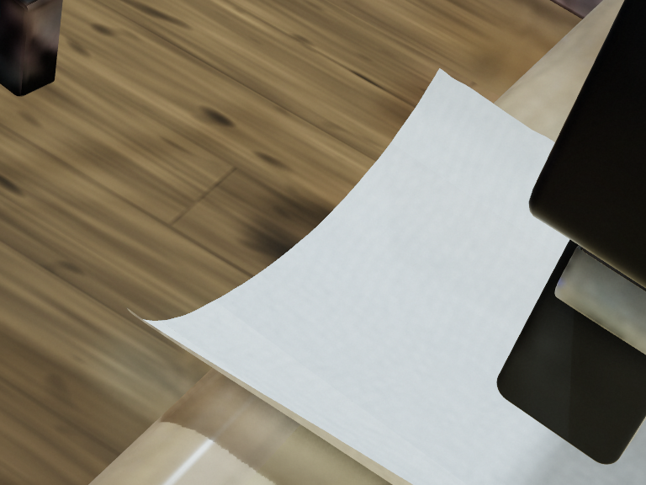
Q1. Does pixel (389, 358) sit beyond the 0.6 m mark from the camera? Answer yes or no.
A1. No

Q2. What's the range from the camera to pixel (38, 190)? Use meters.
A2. 1.58

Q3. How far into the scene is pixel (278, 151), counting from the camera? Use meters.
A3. 1.77

